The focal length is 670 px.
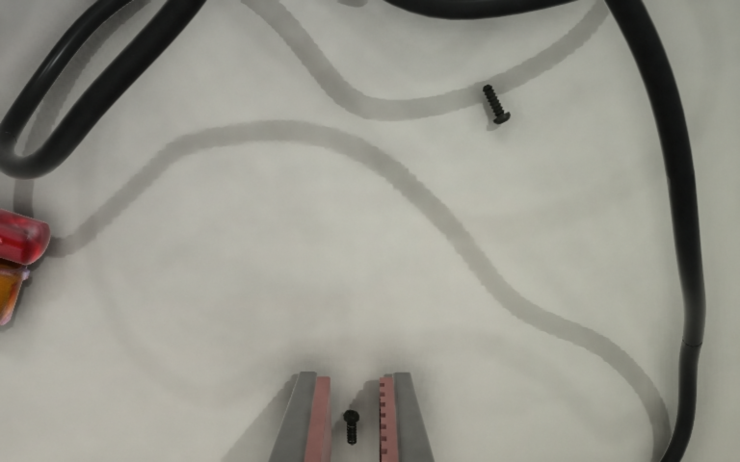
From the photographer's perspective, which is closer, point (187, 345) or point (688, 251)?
point (688, 251)

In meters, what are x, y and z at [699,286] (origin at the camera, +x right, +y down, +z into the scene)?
(0.055, 0.009, 0.111)

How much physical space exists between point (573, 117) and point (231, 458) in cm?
11.5

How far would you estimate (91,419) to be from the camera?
163 mm

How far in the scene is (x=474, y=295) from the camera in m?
0.15

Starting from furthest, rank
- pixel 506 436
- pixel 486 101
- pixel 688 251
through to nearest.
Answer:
pixel 506 436, pixel 486 101, pixel 688 251

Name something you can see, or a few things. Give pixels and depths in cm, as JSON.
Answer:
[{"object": "black cable", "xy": [691, 276], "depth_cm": 10.9}, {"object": "small black screw", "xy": [499, 115], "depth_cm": 14.0}]

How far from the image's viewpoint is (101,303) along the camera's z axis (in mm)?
155

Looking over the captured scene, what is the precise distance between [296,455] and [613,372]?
80mm

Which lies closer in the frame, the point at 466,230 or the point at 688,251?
the point at 688,251

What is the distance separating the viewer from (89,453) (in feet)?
0.54

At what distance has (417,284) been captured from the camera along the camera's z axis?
0.15 metres

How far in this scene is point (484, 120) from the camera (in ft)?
0.47

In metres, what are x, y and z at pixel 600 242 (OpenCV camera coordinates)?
(0.052, 0.002, 0.150)

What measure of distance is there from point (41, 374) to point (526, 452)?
11.9cm

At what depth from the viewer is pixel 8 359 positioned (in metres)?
0.16

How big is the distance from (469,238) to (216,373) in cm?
6.8

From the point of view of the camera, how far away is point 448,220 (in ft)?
0.49
